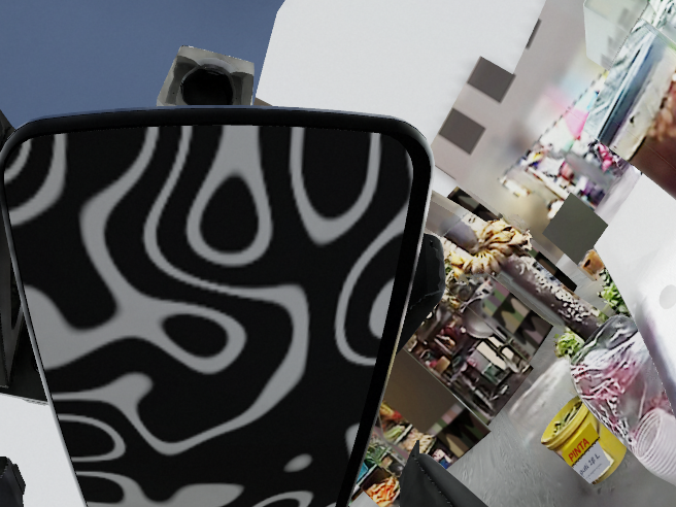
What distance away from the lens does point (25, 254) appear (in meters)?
0.062

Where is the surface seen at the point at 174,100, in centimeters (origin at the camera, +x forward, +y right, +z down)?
(17.3, -6.2, -6.4)

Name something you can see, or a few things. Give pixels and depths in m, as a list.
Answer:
- smartphone [165,259]: 0.070 m

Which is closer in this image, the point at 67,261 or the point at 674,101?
the point at 67,261

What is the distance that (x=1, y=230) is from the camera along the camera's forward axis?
0.068 meters

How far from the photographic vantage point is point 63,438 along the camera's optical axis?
7.9 centimetres

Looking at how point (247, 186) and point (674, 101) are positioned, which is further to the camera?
point (674, 101)

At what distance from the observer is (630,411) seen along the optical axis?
1.348 feet

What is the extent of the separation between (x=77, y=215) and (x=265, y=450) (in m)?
0.064

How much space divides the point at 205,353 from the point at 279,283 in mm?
19

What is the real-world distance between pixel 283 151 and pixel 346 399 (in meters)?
0.053

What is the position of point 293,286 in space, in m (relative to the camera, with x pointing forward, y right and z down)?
(0.079, -0.008, 0.006)

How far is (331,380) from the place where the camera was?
9.0cm

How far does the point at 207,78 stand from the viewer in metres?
0.177

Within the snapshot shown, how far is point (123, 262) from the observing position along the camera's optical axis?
68 mm

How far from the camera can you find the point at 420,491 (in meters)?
0.093

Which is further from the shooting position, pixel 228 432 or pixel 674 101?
pixel 674 101

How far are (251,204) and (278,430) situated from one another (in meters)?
0.050
